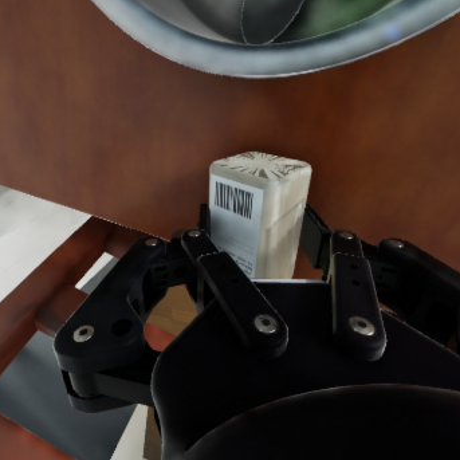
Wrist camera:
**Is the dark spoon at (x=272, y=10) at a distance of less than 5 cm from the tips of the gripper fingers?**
no

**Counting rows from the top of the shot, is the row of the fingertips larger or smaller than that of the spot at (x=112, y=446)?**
smaller

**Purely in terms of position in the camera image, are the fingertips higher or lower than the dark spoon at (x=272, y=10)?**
lower

